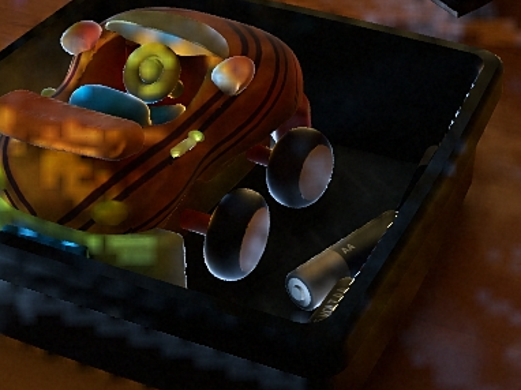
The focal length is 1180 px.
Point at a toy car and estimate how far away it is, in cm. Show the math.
Position in the image: (199, 112)
Opposite edges: (9, 92), (324, 189)
Apparent size = √((324 − 9)² + (189 − 92)²) = 330 px
Actual size ≈ 11.2 cm
Depth = focal length × actual size ÷ apparent size = 1180 × 11.2 ÷ 330 = 40.0 cm
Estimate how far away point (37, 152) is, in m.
0.36
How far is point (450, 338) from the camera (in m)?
0.38
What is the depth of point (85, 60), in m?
0.40
